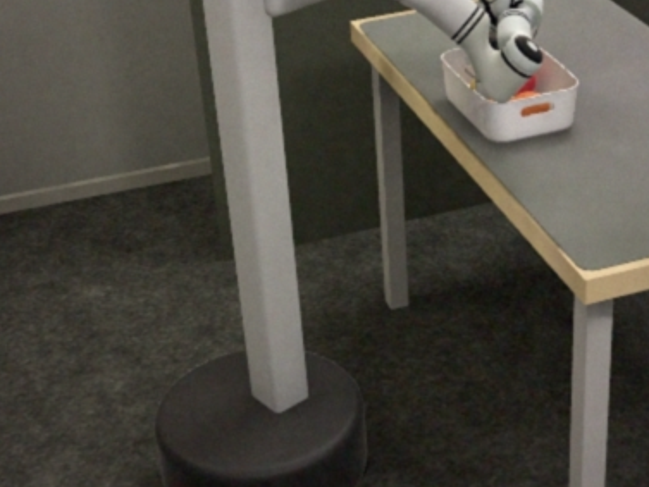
depth of the white plastic box at [493, 114] - 255 cm
greater camera distance (pixel [322, 403], pixel [195, 283]) - pixel [195, 283]
sensor-to-pixel [154, 210] distance - 406 cm
pixel [160, 228] depth value - 397 cm
